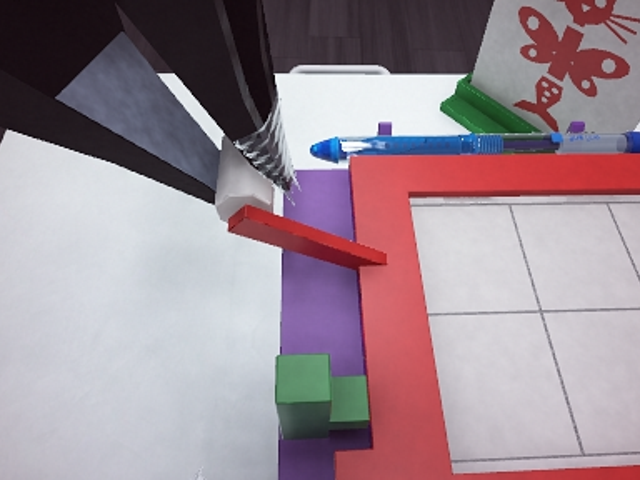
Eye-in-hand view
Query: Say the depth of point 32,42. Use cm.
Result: 12.7
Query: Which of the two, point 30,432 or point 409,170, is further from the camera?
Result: point 30,432
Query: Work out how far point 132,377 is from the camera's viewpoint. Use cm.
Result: 27.9
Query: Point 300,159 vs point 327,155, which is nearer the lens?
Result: point 327,155
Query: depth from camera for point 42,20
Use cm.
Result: 13.2
